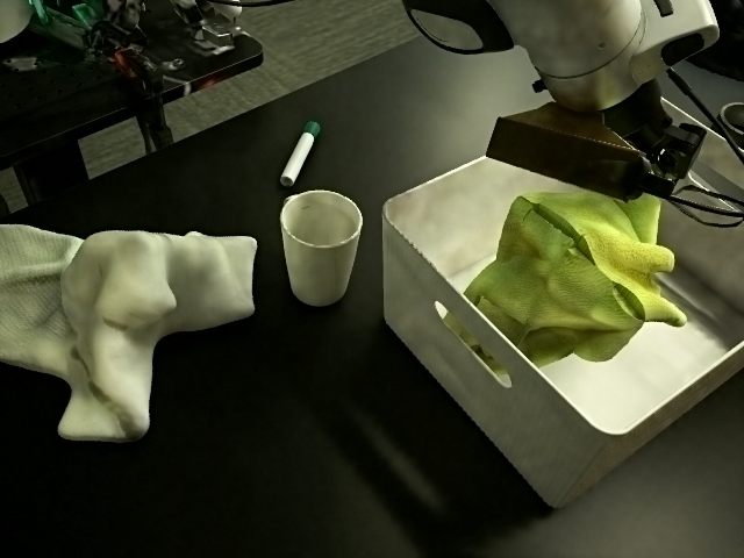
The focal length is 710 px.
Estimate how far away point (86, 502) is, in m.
0.615
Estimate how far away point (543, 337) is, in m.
0.689
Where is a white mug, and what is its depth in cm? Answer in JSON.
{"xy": [322, 223], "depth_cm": 76.5}
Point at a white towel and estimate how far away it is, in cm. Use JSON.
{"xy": [106, 310], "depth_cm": 64.5}
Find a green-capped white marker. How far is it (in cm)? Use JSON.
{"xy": [294, 158], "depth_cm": 90.4}
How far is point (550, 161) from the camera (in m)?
0.576
